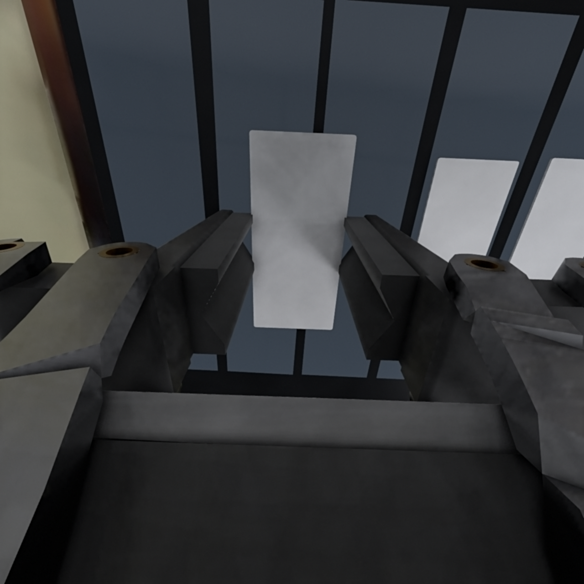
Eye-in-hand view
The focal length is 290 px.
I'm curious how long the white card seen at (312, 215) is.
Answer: close to 7.4 centimeters
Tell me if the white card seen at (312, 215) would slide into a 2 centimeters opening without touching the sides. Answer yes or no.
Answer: No.
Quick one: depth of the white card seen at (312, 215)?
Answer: Roughly 10.3 centimeters.
